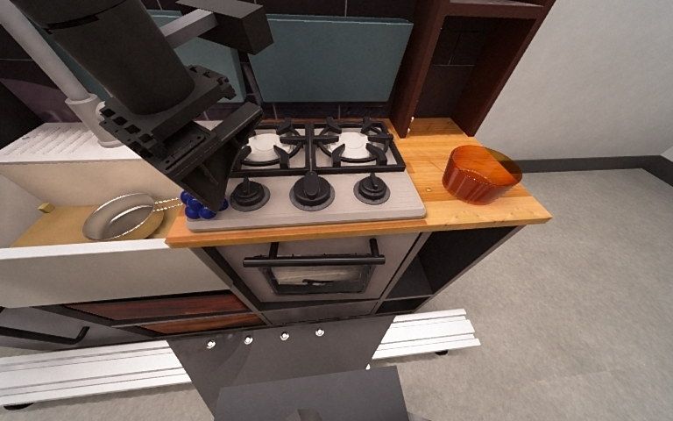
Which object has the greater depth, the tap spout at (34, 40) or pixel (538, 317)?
pixel (538, 317)

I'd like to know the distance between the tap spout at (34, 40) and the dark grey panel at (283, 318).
685 mm

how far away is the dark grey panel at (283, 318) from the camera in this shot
614 mm

